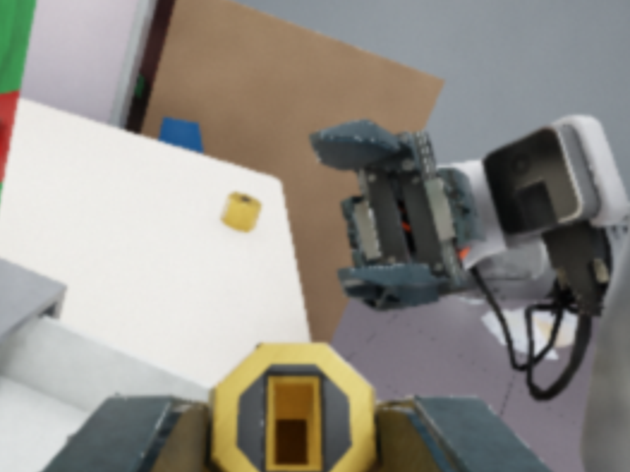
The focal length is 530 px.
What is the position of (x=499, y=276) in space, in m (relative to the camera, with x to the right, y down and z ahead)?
(0.120, 0.025, 0.358)

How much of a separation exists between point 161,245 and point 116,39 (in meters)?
0.36

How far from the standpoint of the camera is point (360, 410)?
6.8cm

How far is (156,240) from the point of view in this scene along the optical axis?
36.3 centimetres

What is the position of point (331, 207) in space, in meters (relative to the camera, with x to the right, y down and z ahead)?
(0.023, -0.053, 0.881)

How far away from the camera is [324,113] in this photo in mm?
795

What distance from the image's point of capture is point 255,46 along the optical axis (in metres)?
0.71

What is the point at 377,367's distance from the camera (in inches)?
70.37

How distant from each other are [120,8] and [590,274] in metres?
0.56

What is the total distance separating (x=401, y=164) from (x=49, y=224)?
8.94 inches

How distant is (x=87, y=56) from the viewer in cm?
59.4

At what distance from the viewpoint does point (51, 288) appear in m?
0.19

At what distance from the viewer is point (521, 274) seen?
1.170ft

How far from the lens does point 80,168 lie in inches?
16.79

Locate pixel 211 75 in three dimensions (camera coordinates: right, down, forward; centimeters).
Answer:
(-14.6, -22.5, 70.3)

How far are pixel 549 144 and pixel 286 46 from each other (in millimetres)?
565

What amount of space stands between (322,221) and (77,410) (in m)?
0.70
